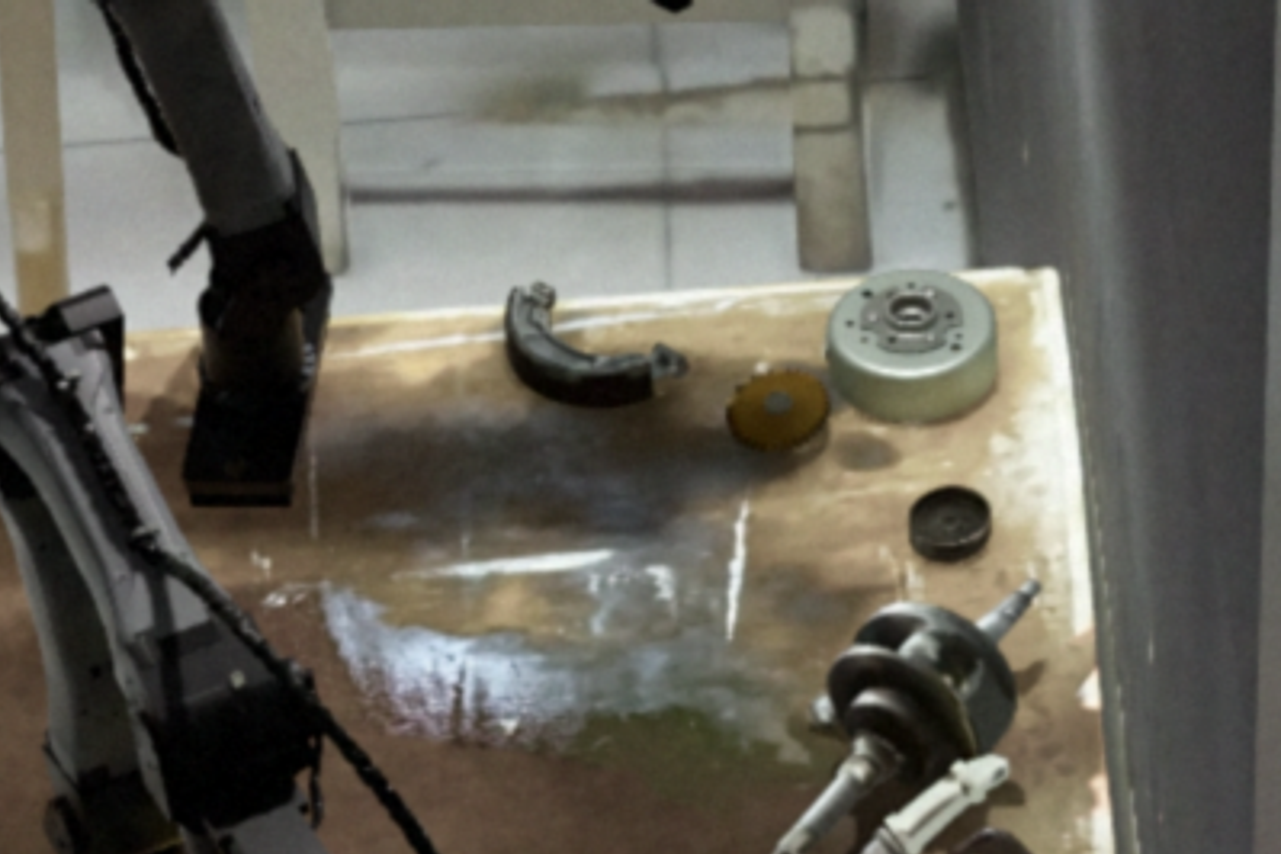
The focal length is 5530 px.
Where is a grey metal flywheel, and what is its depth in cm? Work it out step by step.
Location: (900, 338)
Opposite edges: (825, 345), (997, 345)
Span in pixels = 997 - 825 = 172 px
Physical span ~ 10.6 cm
Distance from the camera = focal length * physical span / span in pixels = 5530 * 10.6 / 172 = 340.8 cm
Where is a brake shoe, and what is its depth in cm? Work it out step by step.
Location: (557, 364)
Opposite edges: (504, 320), (654, 395)
Span in pixels = sqrt((654 - 504)**2 + (395 - 320)**2) = 168 px
Physical span ~ 10.9 cm
Distance from the camera = focal length * physical span / span in pixels = 5530 * 10.9 / 168 = 358.8 cm
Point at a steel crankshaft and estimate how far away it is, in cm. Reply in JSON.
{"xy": [916, 666], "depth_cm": 311.4}
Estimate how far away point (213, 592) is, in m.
2.69
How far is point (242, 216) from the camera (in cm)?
331.4
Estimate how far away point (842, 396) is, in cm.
341.8
